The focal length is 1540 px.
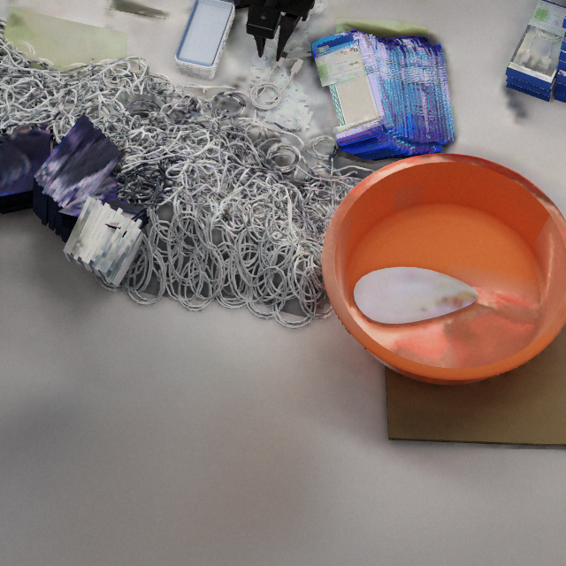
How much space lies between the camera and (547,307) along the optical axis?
2.145 metres

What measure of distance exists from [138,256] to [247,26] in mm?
363

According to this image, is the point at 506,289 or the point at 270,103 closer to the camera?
the point at 506,289

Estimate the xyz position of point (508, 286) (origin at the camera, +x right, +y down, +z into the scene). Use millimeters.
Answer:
(322, 4, 2190)

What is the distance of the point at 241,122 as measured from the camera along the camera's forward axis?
7.646ft

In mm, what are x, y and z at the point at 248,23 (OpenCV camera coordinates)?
(-50, -371, 2194)

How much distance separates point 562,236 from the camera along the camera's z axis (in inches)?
83.18

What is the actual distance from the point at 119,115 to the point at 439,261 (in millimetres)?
537

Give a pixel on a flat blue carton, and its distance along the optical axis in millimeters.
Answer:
[397,92], 2322 millimeters

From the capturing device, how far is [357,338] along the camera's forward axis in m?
2.042

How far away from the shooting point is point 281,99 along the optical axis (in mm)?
2334

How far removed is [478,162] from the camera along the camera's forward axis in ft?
7.113

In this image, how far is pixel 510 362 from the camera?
6.643 feet

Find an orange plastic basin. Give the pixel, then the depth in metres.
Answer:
[465, 238], 2.226 metres

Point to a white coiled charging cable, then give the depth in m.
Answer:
(253, 99), 2.334 m

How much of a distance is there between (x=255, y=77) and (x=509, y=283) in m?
0.513

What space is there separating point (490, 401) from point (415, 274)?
213 millimetres

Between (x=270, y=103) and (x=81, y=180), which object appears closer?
(x=81, y=180)

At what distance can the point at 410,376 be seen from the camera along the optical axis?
2098 mm

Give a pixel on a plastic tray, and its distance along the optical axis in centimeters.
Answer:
(204, 34), 237.3 centimeters
